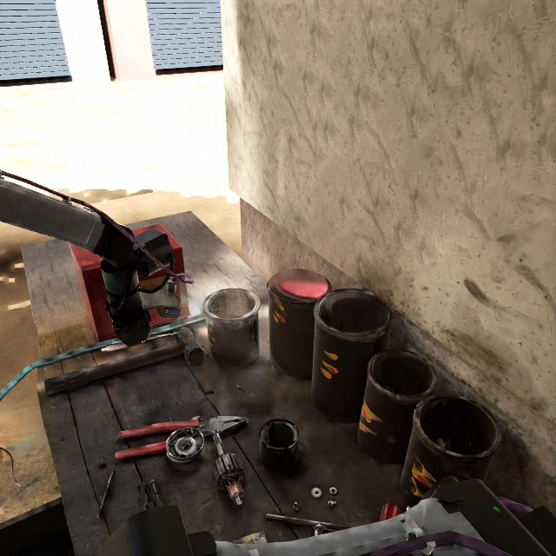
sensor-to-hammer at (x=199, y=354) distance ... 87.3 centimeters.
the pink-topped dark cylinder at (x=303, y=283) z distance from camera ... 80.8 centimeters.
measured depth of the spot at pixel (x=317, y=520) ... 62.3 centimeters.
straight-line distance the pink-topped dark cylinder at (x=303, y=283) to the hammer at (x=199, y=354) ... 24.3 centimeters.
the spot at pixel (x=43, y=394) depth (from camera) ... 81.8 centimeters.
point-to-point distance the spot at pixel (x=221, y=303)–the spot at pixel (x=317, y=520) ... 42.6 centimeters.
